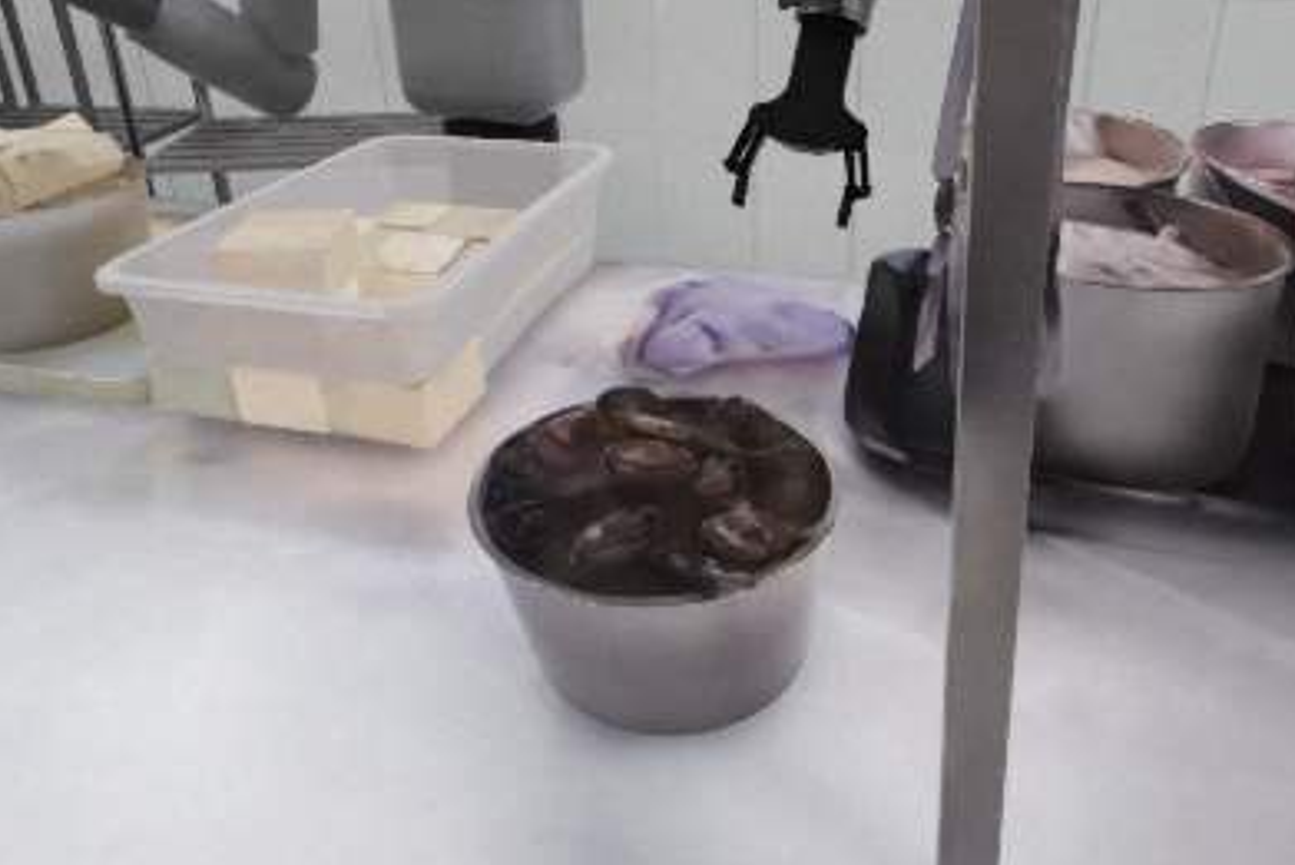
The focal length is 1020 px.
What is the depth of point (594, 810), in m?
0.423
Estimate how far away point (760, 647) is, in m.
0.443
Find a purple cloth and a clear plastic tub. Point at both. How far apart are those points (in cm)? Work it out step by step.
Purple cloth: pixel (654, 339), depth ≈ 80.2 cm
Clear plastic tub: pixel (498, 303), depth ≈ 74.8 cm
Gap in the image plane ≈ 11.4 cm
Depth gap = 80.2 - 74.8 = 5.4 cm
Distance = √(gap in the image plane² + depth gap²) = √(11.4² + 5.4²) = 12.6 cm
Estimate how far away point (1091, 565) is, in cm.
56.2
